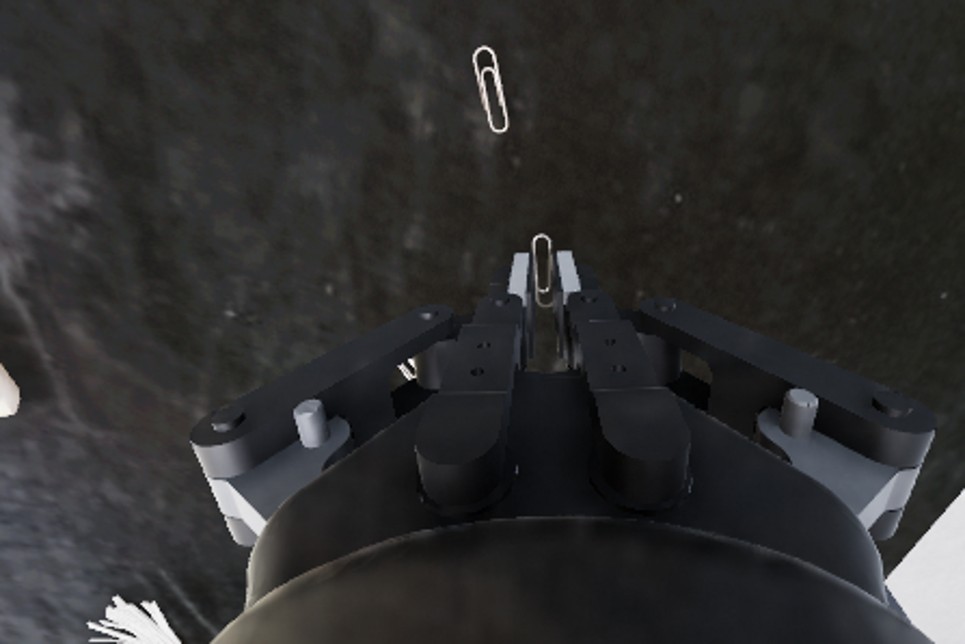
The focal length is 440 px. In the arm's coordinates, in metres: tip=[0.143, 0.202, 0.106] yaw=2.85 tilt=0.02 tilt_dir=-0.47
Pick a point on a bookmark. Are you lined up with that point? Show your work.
Bookmark: pixel (124, 612)
Going straight down, the gripper lands at: (544, 255)
Gap right in the picture ≈ -0.281 m
Gap up in the picture ≈ -0.239 m
Picture right, in the arm's axes = (cos(yaw), sin(yaw)) = (cos(2.85), sin(2.85)) = (-0.958, 0.287)
Picture up, in the arm's axes = (-sin(yaw), cos(yaw)) = (-0.287, -0.958)
Move = gap right · picture right + gap up · picture up = -0.281 · (-0.958, 0.287) + (-0.239) · (-0.287, -0.958) = (0.338, 0.148) m
New position = tip + move = (0.143, 0.202) + (0.338, 0.148) = (0.481, 0.350) m
Distance to move = √(0.338² + 0.148²) = 0.369 m
Lined up (within 0.02 m)? 0.369 ≥ 0.02, so no
